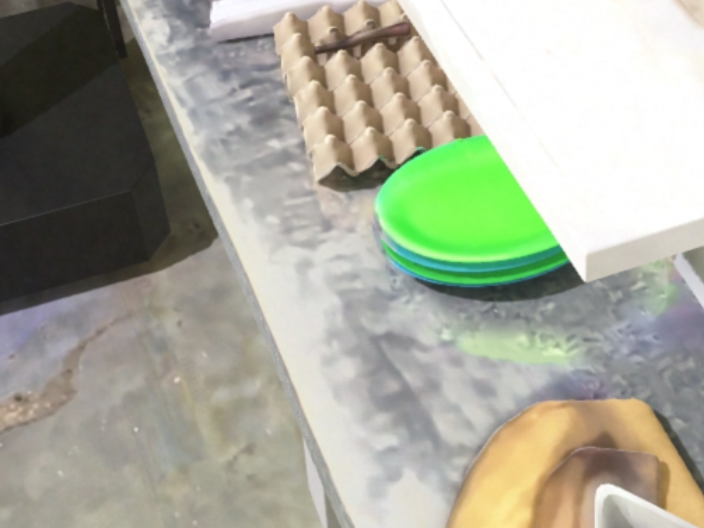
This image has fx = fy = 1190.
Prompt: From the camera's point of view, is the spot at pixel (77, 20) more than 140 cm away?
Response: yep

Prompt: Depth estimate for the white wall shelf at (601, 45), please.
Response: The camera is 116.2 cm from the white wall shelf at (601, 45).

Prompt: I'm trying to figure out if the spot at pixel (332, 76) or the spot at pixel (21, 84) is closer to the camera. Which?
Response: The spot at pixel (332, 76) sits closer.

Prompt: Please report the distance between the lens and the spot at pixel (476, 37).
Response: I'd estimate 117.8 cm.

